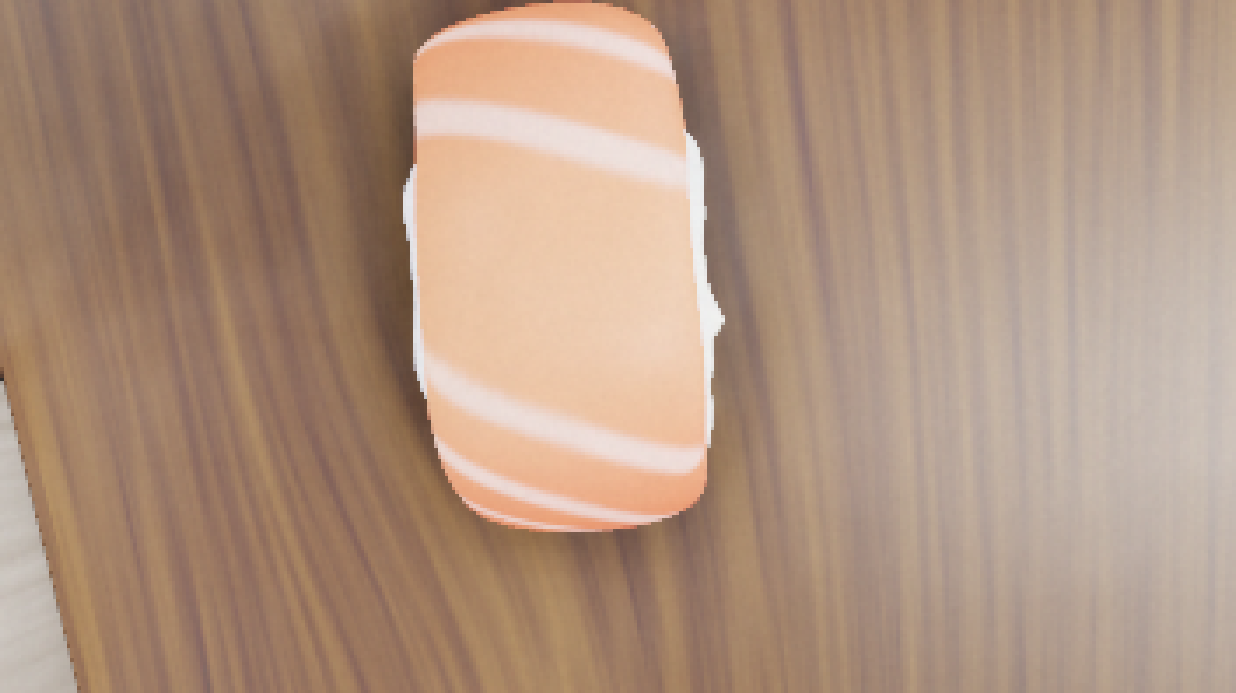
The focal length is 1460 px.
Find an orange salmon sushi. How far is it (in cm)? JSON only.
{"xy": [607, 355], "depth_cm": 15.1}
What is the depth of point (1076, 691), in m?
0.18
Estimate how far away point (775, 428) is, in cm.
17.8
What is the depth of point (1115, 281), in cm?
16.8
